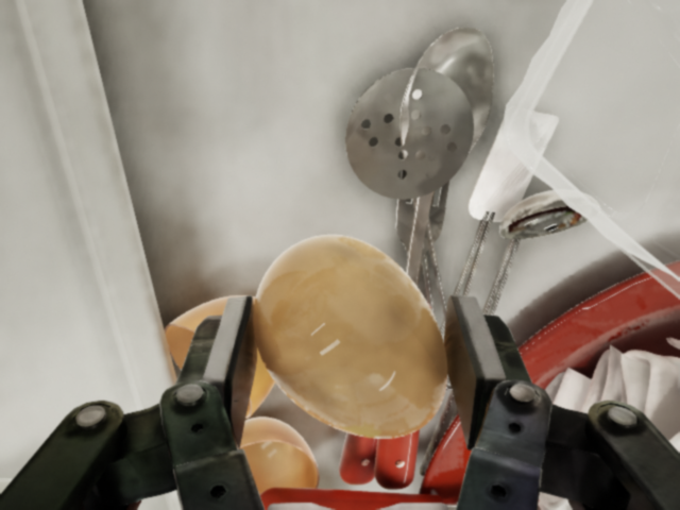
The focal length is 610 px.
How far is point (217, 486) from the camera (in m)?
0.101
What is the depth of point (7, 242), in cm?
20.7
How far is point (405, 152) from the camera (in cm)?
21.9
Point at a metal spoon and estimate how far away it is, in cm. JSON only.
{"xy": [462, 51], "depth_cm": 20.3}
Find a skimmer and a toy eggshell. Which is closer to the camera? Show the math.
Skimmer: pixel (435, 86), depth ~ 20.8 cm
Toy eggshell: pixel (322, 308), depth ~ 14.1 cm
Compare the depths: 14.1 < 20.8
Answer: toy eggshell
